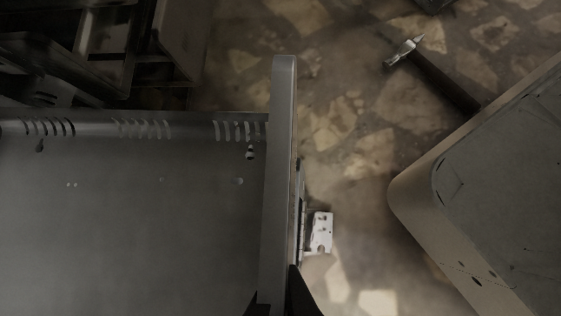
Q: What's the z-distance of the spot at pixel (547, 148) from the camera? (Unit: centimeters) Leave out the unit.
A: 29.0
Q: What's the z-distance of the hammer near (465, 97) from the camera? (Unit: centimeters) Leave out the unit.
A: 53.4
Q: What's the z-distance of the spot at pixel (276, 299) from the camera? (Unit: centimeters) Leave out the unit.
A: 7.8
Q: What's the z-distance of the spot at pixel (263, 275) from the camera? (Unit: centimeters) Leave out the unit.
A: 8.0
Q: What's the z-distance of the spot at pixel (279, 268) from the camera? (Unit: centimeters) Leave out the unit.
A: 8.0
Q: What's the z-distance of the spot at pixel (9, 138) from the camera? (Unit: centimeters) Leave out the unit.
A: 21.9
